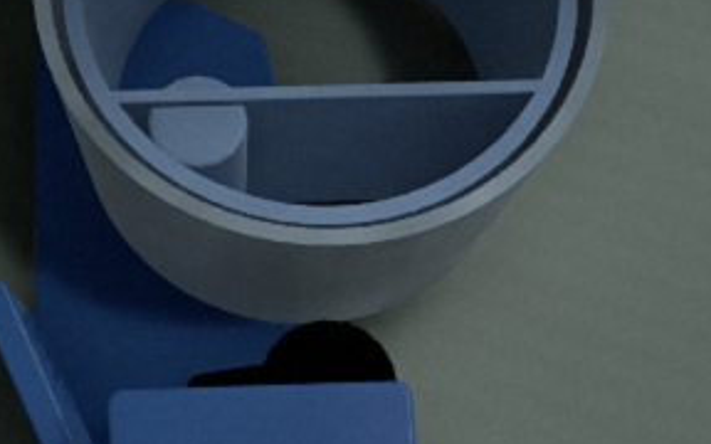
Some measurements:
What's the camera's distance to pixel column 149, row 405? Roughly 0.124 m from the viewpoint.
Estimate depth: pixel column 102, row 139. I'd say 0.134 m.
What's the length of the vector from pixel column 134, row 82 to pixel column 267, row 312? Looks like 0.052 m.
